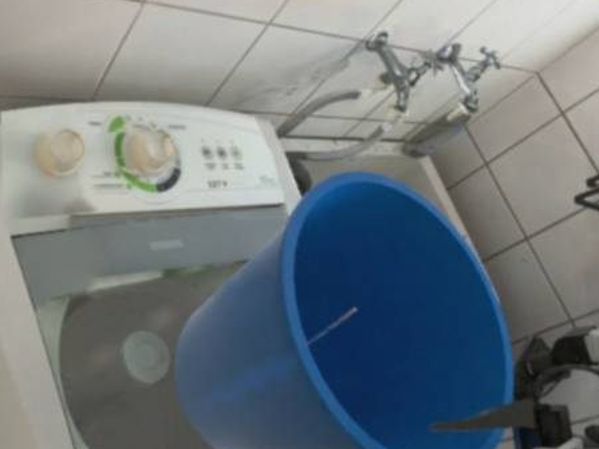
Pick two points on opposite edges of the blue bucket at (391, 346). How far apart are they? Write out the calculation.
Real size ≈ 32.5 cm
Opposite edges: (201, 306), (509, 337)
Size in the image = √((509 - 201)² + (337 - 306)²) = 310 px
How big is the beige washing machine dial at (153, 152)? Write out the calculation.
Real size ≈ 5.9 cm
Opposite edges: (131, 160), (174, 145)
Size in the image = √((174 - 131)² + (160 - 145)²) = 46 px
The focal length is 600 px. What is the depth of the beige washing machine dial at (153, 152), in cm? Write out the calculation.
Depth = focal length × real size / size in the image = 600 × 5.9 / 46 = 77.0 cm
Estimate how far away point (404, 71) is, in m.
0.982
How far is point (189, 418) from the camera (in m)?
0.694
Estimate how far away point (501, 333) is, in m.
0.625
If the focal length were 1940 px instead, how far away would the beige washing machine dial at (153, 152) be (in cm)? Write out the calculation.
Depth = focal length × real size / size in the image = 1940 × 5.9 / 46 = 248.8 cm
